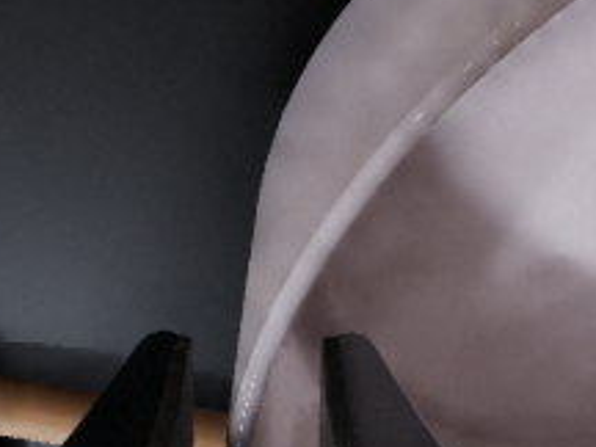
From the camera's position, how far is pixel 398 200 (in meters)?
0.126

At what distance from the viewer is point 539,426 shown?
0.155m

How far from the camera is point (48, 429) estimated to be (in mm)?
130

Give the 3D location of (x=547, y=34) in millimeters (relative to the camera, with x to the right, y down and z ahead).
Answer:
(30, -23, 117)

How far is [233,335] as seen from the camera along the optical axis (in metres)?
0.137

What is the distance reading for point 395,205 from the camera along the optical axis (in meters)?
0.126

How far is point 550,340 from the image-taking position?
0.146m

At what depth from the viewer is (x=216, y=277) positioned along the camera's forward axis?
13.1 centimetres

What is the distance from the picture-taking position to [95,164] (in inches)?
4.61

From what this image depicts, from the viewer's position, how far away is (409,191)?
126 millimetres
